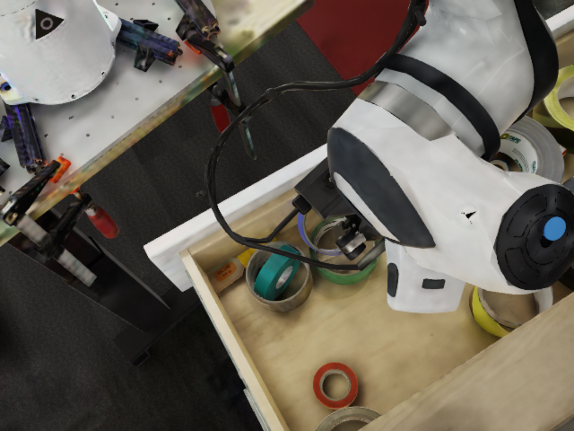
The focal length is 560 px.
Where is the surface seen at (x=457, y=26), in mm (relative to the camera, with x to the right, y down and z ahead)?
(113, -125, 367)

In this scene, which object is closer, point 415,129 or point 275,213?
point 415,129

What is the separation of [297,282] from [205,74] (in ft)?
1.01

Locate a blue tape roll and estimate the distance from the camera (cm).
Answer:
(305, 236), 68.5 cm

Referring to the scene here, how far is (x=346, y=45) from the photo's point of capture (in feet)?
5.81

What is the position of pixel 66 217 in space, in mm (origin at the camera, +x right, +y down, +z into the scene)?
(-303, 3, 765)

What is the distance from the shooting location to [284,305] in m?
0.68

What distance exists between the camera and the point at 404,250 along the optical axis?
47.4cm

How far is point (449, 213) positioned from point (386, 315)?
1.201 ft

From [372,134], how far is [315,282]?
15.30 inches

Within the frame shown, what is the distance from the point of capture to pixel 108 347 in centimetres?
146.2

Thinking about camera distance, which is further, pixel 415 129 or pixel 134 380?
pixel 134 380

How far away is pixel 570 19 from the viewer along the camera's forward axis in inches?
28.45

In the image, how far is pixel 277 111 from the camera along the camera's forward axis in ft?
5.60

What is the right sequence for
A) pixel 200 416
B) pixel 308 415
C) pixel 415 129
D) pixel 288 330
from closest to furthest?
pixel 415 129, pixel 308 415, pixel 288 330, pixel 200 416

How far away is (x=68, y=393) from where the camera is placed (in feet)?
4.67

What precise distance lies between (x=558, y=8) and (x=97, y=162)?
161.9cm

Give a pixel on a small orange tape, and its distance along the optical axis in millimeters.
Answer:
[332,369], 657 millimeters

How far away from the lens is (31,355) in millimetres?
1476
